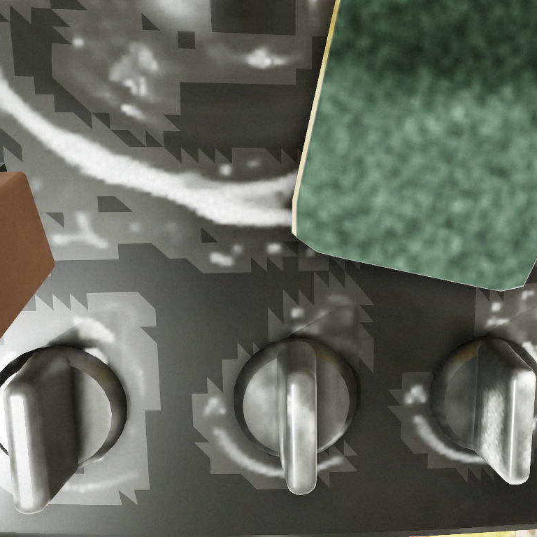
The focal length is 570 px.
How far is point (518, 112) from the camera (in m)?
0.16
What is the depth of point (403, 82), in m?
0.16
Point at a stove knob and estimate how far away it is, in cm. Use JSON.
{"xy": [55, 386], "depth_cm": 16.4}
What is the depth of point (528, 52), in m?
0.16
